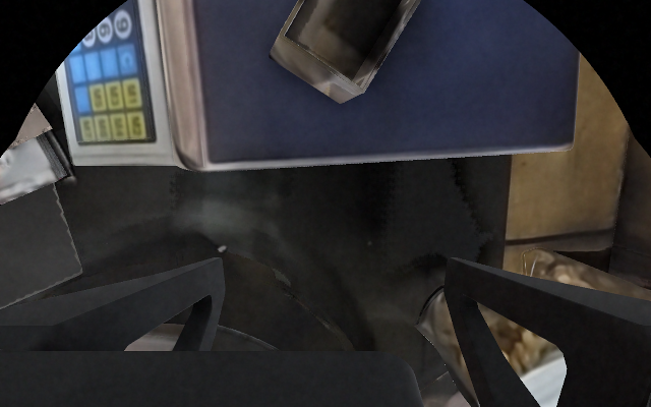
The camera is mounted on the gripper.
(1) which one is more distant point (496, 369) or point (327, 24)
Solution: Point (327, 24)
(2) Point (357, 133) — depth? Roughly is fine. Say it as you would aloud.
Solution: Nineteen centimetres
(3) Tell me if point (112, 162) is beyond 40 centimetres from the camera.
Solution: No
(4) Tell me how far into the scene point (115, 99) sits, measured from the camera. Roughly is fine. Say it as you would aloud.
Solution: Twenty-one centimetres
